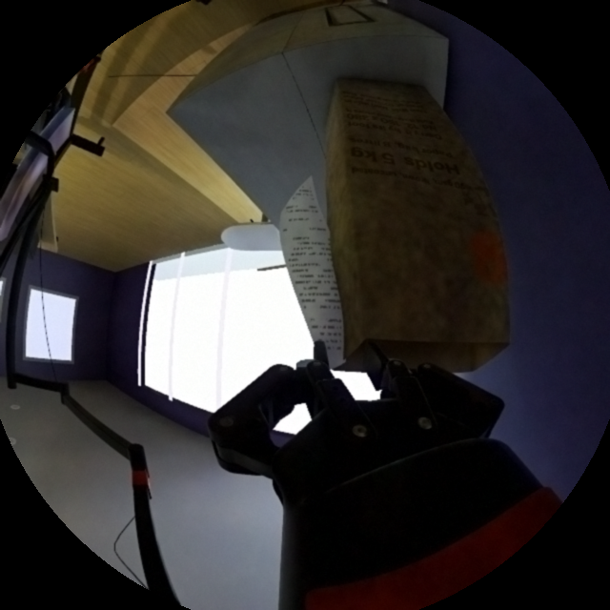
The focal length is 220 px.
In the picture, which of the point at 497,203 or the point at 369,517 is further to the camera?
the point at 497,203

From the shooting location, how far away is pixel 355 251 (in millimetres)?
155

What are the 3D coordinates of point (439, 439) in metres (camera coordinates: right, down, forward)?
(0.050, 0.050, 0.062)

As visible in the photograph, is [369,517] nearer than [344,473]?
Yes

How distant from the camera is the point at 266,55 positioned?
17.2 cm

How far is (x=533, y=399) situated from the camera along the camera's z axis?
11.3 centimetres

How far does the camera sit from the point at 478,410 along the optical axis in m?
0.071

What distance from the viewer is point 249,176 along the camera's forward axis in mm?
451

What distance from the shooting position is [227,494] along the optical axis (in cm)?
127.0

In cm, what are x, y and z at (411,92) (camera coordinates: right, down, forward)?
(15.0, -29.9, 18.8)

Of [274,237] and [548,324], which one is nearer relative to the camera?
[548,324]

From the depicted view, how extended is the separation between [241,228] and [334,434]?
1.214m

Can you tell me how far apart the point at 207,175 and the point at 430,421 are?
1841 mm

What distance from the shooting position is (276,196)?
0.534 m

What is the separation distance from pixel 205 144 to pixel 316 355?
452 millimetres

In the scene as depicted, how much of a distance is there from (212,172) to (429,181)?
1.684 metres

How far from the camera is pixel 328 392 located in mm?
88
